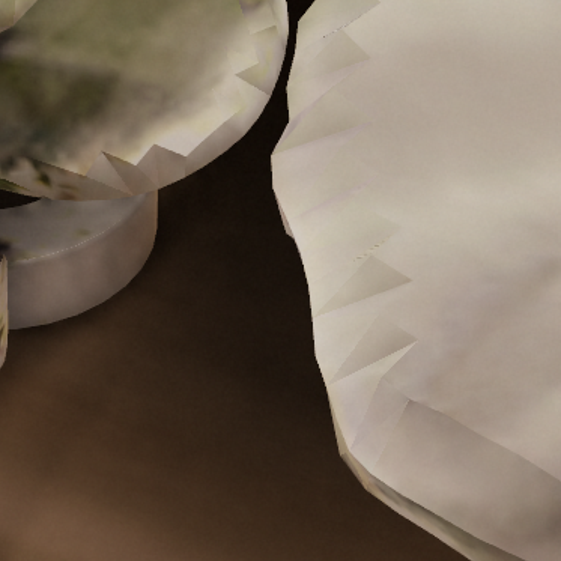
Operator: Range to the spot at pixel 271,227 in centimetres?
Robot: 53.4 cm
Operator: I want to know how far the spot at pixel 549,504 is from the camera. (Unit: centimetres)
Robot: 40.5 cm
Operator: Would you say the spot at pixel 447,241 or the spot at pixel 81,360 is farther from the camera?
Robot: The spot at pixel 81,360
